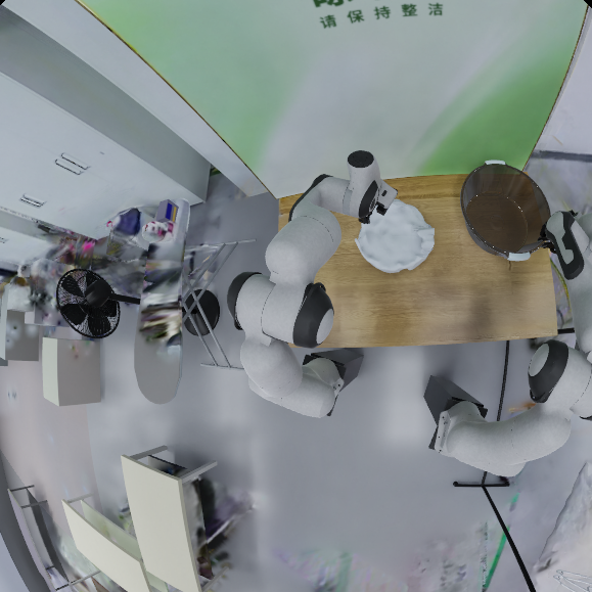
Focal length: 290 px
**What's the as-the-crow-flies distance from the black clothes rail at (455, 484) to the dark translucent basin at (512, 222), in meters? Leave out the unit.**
1.55

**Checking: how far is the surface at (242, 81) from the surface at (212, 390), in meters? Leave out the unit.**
2.02

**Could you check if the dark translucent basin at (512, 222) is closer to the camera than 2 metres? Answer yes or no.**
yes

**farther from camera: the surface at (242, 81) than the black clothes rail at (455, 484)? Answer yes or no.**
no

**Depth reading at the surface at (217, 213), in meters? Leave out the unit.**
2.33

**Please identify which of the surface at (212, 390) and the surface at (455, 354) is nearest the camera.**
surface at (455, 354)

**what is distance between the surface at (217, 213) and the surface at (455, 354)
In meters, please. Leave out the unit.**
2.11

